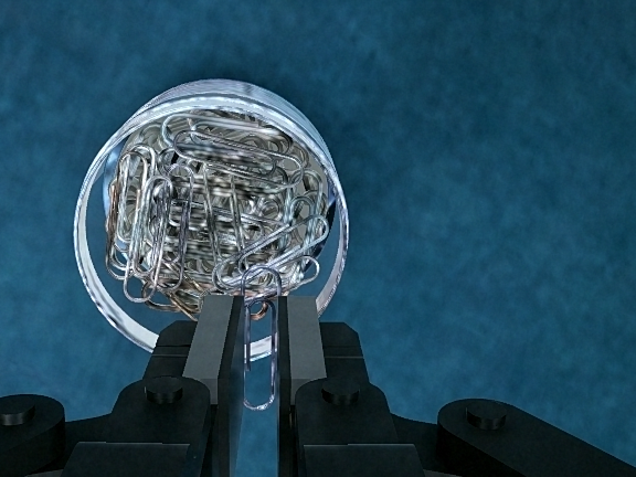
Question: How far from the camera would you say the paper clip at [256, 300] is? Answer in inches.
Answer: 6.3 in.

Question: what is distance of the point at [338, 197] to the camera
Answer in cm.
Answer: Close to 18.1 cm.

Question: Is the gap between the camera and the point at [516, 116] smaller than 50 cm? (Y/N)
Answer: Y.

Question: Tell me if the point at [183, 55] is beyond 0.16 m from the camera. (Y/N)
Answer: Y.

